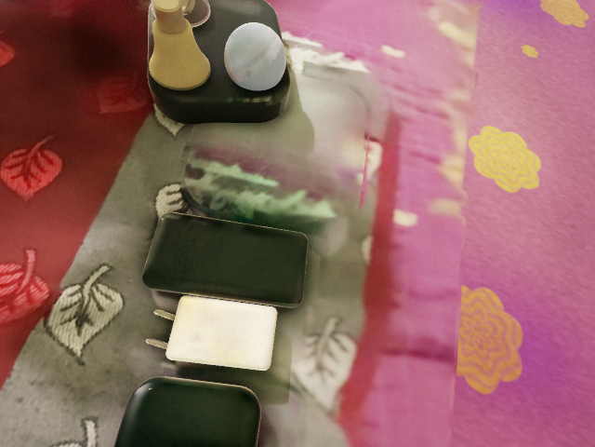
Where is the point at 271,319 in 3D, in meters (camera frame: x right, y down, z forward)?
(-0.020, 0.072, 0.238)

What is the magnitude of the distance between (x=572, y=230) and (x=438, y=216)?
157 millimetres

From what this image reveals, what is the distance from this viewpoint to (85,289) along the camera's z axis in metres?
0.252

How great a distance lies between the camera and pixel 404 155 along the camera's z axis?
0.350 metres

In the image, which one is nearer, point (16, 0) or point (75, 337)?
point (75, 337)

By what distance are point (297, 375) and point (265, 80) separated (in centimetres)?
26.0

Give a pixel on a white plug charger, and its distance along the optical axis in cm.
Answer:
(244,331), 23.1 cm

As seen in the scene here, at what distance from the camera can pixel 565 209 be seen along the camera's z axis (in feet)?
1.168

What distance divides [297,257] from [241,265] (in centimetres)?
4.8

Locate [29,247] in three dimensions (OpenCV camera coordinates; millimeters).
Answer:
(-217, 19, 256)

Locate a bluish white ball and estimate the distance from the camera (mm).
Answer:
(262, 69), 289 mm

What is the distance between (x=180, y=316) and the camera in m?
0.229

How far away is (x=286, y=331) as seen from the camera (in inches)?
10.22

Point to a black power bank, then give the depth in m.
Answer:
[240,263], 0.258 m

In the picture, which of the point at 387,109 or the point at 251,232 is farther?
the point at 387,109

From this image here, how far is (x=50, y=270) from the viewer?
0.253 m

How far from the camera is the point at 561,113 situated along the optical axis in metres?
0.422

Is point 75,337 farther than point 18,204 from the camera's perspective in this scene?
No

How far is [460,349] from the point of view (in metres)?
0.277

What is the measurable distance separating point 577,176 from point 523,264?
157mm
